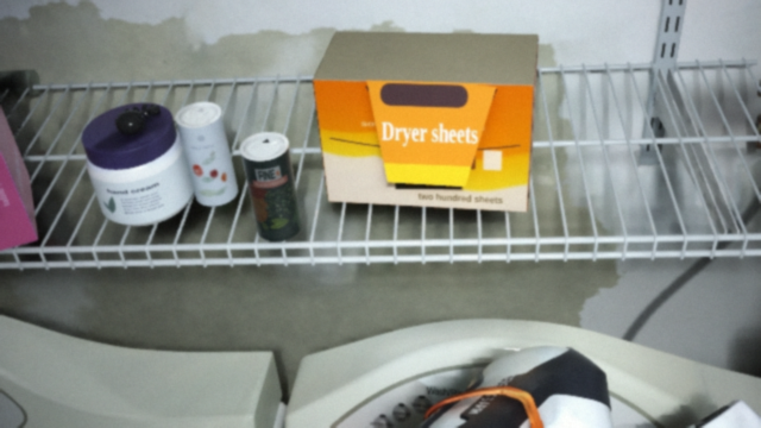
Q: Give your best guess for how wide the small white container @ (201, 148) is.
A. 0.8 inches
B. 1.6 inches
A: B. 1.6 inches
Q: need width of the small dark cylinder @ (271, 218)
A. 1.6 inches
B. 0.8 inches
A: A. 1.6 inches
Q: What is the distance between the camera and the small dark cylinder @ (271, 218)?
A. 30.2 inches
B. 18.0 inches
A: A. 30.2 inches
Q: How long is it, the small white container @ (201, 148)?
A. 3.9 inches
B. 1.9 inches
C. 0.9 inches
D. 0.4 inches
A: A. 3.9 inches
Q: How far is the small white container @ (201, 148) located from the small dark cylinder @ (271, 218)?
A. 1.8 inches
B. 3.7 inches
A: B. 3.7 inches
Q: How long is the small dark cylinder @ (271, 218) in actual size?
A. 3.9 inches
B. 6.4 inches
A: A. 3.9 inches
